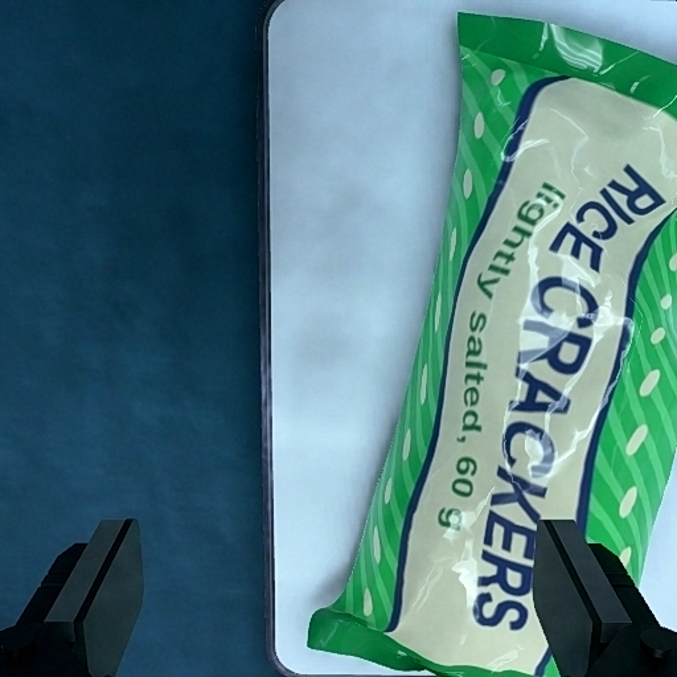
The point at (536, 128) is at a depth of 19 centimeters.
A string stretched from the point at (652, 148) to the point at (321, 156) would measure 9 centimeters.
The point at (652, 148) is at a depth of 20 centimeters.
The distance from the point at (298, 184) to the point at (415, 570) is 11 centimeters.
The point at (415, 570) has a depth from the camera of 22 centimeters.
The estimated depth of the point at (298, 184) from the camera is 22 centimeters.
